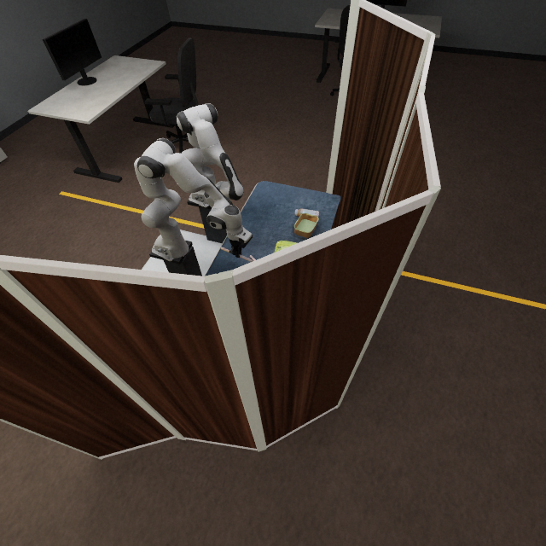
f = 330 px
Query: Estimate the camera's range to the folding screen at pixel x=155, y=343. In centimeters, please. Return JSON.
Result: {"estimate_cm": 93}
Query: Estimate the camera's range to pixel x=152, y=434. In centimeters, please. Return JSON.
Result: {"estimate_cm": 191}
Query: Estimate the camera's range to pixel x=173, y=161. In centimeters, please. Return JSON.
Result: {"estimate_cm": 146}
